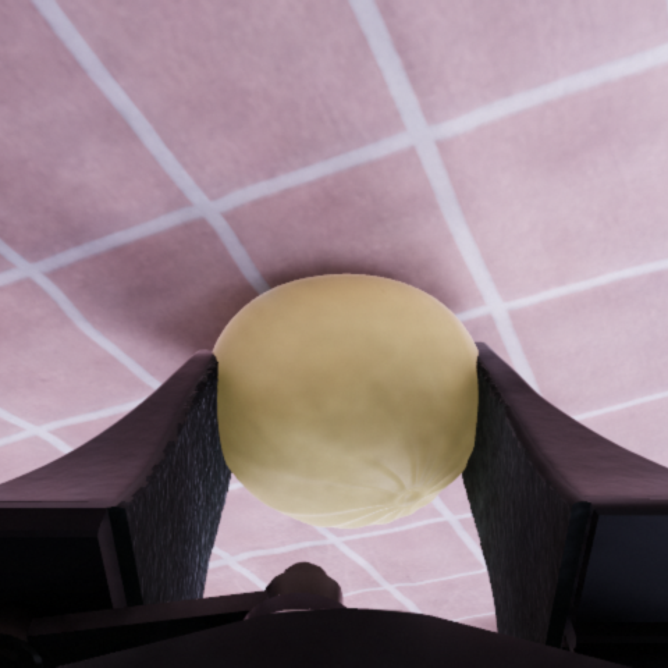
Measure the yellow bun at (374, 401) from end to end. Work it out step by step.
Actual size ≈ 4.6 cm
Endpoints: (217, 401), (478, 401)
Apparent size = 478 - 217 = 261 px
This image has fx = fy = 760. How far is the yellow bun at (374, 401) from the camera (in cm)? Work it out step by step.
Depth = focal length × actual size / apparent size = 760 × 4.6 / 261 = 13.4 cm
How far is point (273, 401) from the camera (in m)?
0.128
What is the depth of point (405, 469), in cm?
13.4
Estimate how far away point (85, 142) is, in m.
0.121
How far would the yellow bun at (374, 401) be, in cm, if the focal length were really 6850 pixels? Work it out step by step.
Depth = focal length × actual size / apparent size = 6850 × 4.6 / 261 = 120.7 cm
